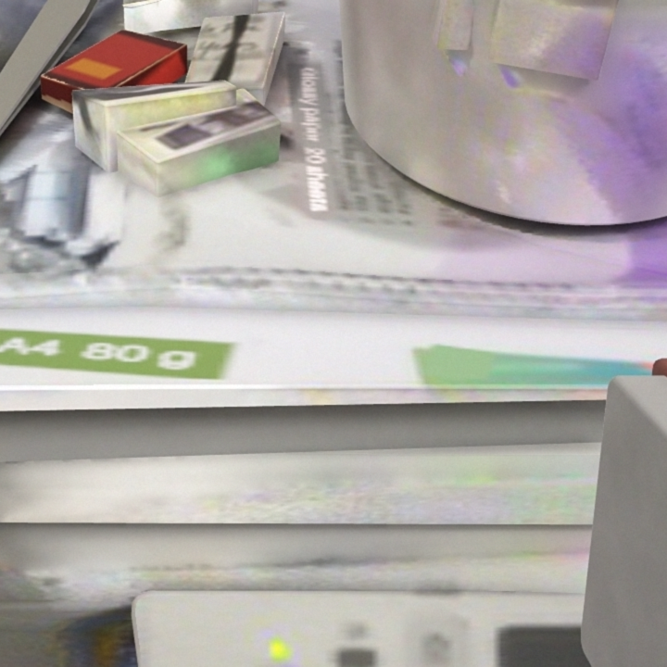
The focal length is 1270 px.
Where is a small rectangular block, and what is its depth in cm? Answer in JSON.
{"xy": [256, 144], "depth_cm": 27.8}
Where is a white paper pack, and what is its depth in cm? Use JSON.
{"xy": [543, 367], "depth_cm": 25.2}
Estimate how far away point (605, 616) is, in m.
0.074
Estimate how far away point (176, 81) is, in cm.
31.7
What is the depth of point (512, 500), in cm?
27.5
